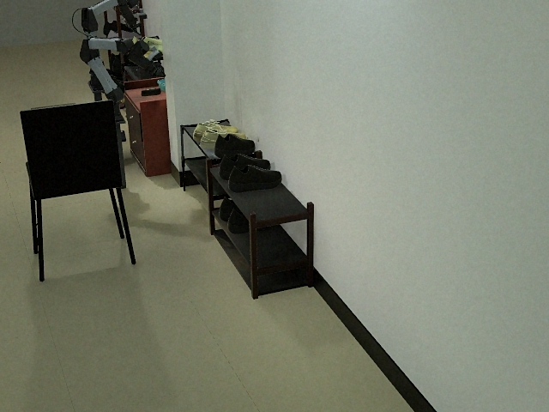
Query: From where the camera is, is the point at (225, 384) the more distant one compared to the black shoe @ (245, 184)?
A) No
B) Yes
Result: A
Query: For this image, is the black chair @ (75, 163) less than 2 m away from the camera?
A) No
B) Yes
Result: A
Query: Compare the point at (272, 382) with the point at (250, 183): which one is closer to the camera?
A) the point at (272, 382)
B) the point at (250, 183)
Result: A
Query: Give the depth of the point at (177, 305) relative to the camera.
A) 3.41 m
B) 1.61 m
C) 0.36 m
D) 0.76 m
Result: A
Query: Range to the point at (168, 372)?
A) 1.06 m
B) 1.78 m
C) 2.99 m
D) 0.64 m
Result: C
Query: What's the depth to the point at (91, 114)?
A) 3.31 m
B) 5.70 m
C) 1.92 m
D) 1.12 m
Result: A
